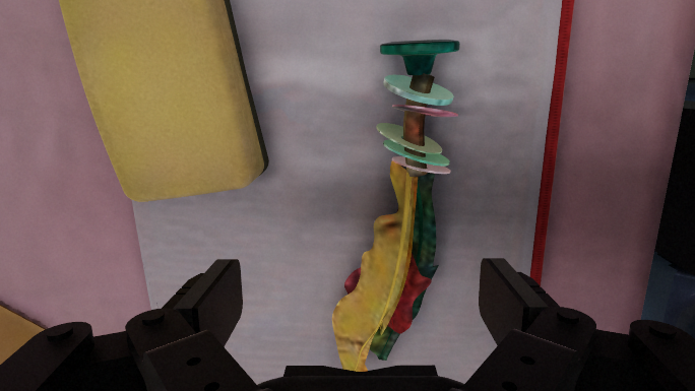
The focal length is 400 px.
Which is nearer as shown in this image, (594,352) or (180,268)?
(594,352)

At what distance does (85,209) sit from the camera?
0.255 meters

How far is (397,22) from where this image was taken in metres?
0.204

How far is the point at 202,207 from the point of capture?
0.803ft

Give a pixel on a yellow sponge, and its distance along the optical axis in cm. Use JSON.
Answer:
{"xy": [180, 104], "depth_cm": 19.5}

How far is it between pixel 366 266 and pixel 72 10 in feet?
0.617

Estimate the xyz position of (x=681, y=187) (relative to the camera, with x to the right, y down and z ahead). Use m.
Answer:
(0.307, -0.007, 0.362)

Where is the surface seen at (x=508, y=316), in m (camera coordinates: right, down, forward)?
(0.046, 0.035, 0.116)

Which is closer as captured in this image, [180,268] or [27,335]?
[180,268]

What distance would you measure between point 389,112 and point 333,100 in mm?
31

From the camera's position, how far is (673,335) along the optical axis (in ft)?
0.287

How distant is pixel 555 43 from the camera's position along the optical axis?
0.670 ft

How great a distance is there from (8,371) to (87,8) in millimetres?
165

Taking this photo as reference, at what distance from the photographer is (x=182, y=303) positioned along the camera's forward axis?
11.1cm

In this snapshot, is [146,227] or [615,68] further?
[146,227]

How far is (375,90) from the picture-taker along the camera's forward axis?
215 millimetres

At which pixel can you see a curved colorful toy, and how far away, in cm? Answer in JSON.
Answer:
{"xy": [392, 266], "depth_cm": 21.6}

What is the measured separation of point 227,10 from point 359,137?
9.3 cm

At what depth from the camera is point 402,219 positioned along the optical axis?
0.691 feet
